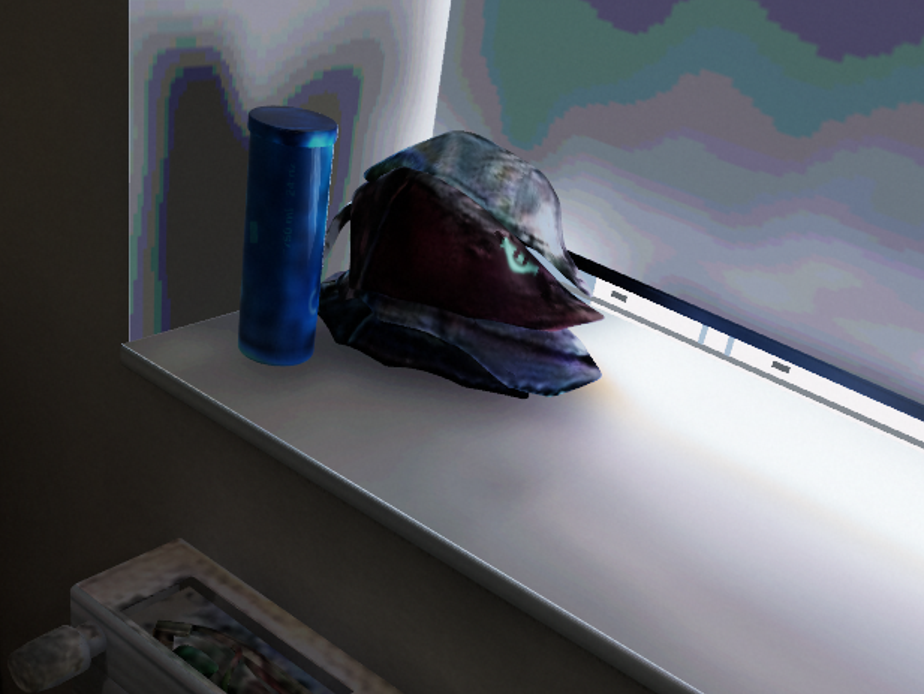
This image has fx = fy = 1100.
How far apart are the dark red peaked cap near (411, 212) and the blue cylindrical container near (276, 279) in real space, point to point? Use metres. Tell me briefly. -> It's about 0.134m.
will need to grip the radiator thermostat knob, how wide is it
Use metres. Tell me briefly. -> Somewhere near 0.043m.
Would a 0.035m slot accommodate the blue cylindrical container widthwise? Answer yes or no. -> no
If you measured the blue cylindrical container with a tape, what would you get along its longest side? Use metres. Tell me briefly. -> Looks like 0.226m.
